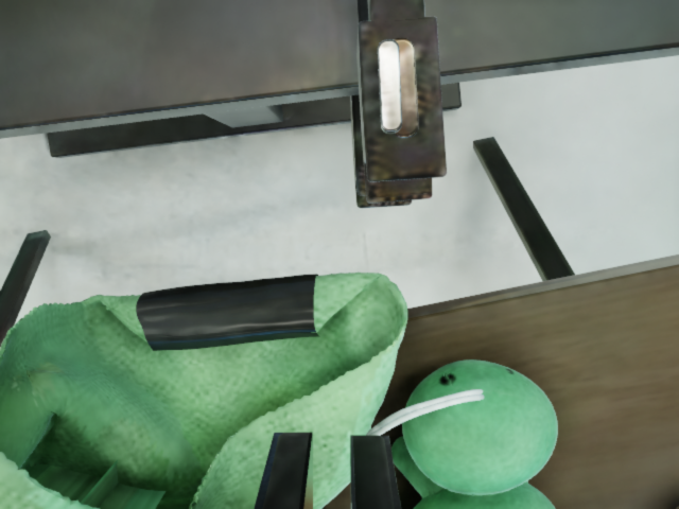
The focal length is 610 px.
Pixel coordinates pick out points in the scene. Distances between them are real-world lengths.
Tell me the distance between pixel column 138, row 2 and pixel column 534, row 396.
Approx. 0.148 m.
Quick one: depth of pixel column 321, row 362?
Approx. 0.168 m.
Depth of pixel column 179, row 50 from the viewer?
Approx. 0.166 m.
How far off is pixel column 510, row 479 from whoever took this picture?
Approx. 0.152 m.
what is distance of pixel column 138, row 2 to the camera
Approx. 0.164 m.
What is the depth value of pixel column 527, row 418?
Approx. 0.152 m.
